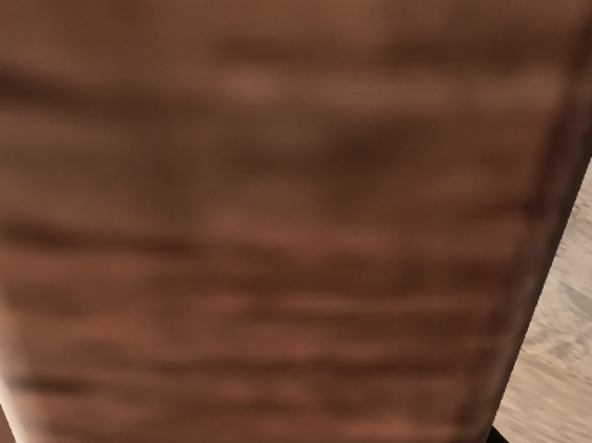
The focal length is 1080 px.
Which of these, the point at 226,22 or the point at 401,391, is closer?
the point at 226,22

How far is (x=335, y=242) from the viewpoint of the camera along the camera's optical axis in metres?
0.05

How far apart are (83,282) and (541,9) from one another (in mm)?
23

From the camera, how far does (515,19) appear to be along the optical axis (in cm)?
3.6

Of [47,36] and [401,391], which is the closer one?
[47,36]

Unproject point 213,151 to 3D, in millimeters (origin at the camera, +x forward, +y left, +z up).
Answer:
(41, 3, 3)

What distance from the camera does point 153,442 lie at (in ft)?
0.20

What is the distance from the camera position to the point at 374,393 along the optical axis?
0.186 ft

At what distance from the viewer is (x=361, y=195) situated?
0.04 metres

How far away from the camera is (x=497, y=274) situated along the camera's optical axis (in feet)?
0.16

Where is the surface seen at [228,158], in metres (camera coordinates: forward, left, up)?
(0.041, 0.003, 0.002)

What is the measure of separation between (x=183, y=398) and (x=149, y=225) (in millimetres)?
15

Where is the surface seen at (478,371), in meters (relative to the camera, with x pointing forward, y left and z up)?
(0.055, -0.009, -0.008)

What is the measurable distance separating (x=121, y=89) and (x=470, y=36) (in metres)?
0.01

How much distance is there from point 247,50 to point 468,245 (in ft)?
0.05

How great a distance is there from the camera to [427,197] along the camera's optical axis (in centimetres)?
4.4

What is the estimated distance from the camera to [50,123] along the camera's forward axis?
0.129ft

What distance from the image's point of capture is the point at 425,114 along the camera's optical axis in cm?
4.0
